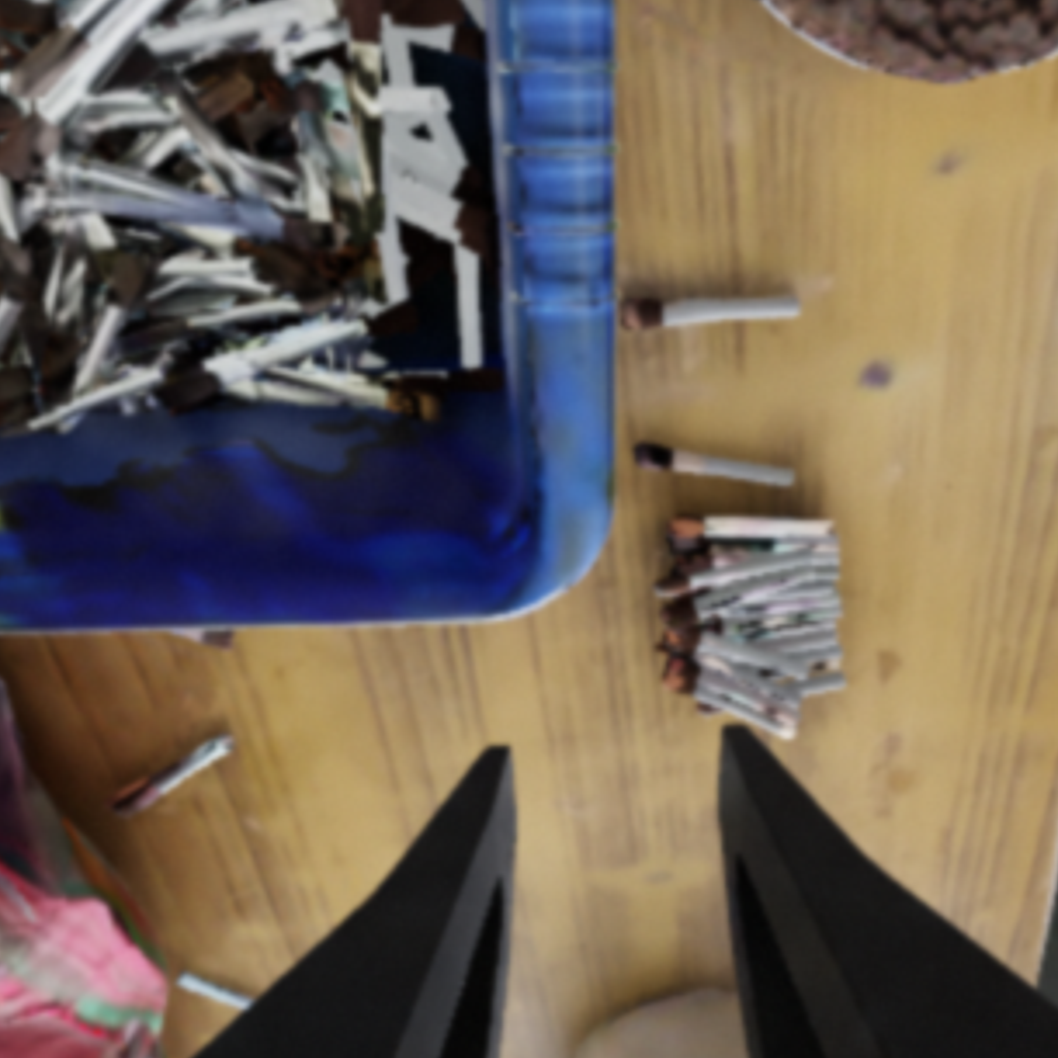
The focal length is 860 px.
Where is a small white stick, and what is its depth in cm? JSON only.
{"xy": [660, 463], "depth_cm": 18.6}
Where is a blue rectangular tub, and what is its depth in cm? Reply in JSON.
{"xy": [383, 553], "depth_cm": 12.0}
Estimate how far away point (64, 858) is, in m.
0.205
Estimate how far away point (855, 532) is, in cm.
20.0
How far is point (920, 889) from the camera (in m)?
0.255
